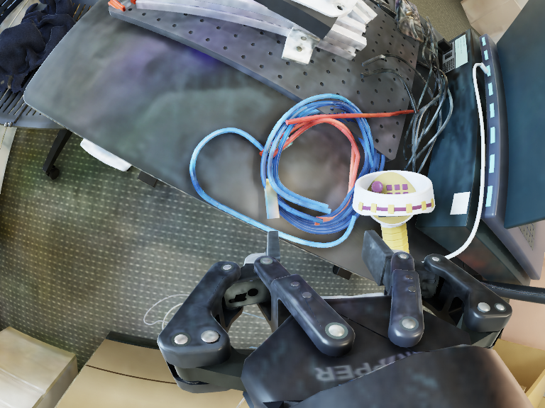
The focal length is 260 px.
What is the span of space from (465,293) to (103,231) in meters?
1.01

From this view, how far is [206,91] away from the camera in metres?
0.27

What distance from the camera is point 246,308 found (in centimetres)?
93.1

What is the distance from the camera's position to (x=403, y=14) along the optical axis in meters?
0.37

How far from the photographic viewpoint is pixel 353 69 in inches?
12.52

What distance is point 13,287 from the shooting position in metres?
0.64

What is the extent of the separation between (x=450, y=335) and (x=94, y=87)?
14.57 inches

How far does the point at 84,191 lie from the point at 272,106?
865 mm

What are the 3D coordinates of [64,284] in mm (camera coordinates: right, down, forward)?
(-803, 312, 729)

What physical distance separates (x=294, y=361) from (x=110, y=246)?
0.96 meters

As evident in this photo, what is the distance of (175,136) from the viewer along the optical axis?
0.845 feet

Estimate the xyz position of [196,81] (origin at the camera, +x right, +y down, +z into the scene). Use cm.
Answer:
(-8.8, -14.3, 26.8)

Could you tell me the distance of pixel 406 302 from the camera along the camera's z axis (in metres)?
0.08

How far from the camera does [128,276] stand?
32.05 inches

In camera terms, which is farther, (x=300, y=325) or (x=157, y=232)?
(x=157, y=232)

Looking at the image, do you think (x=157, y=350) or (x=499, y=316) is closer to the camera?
(x=499, y=316)
